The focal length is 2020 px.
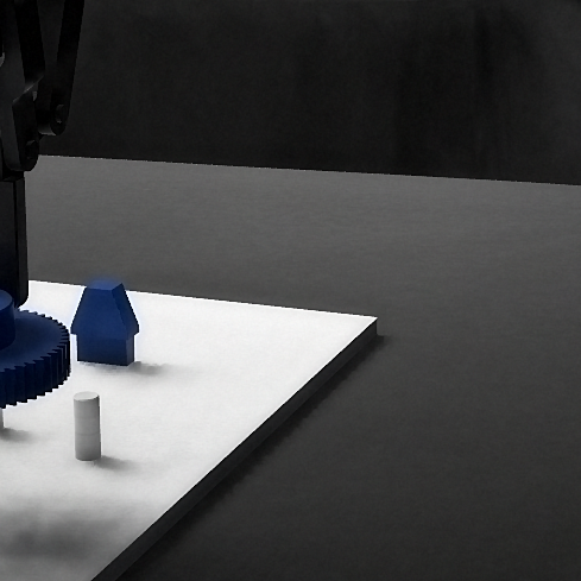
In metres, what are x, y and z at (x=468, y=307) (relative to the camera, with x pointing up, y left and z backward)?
(-0.006, -0.066, -0.754)

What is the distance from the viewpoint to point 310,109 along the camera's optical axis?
1730 millimetres

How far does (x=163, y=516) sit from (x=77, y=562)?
3.7 centimetres

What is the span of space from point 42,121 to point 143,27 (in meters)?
1.21

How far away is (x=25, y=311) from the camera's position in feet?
1.87

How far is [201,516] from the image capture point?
0.57 metres

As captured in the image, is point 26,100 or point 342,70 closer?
point 26,100

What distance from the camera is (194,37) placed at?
1742mm

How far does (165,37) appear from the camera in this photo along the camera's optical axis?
1750mm

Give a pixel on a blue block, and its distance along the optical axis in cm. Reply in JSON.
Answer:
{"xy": [114, 316], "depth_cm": 66.8}

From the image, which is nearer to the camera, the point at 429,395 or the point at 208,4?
the point at 429,395

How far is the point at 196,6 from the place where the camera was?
173.3cm

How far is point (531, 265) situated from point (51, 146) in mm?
1039

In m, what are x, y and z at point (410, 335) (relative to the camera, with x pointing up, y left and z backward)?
(-0.016, -0.043, -0.722)

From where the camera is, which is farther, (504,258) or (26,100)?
(504,258)

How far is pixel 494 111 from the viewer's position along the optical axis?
168.3cm

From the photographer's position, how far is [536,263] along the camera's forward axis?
809 millimetres

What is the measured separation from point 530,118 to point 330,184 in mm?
763
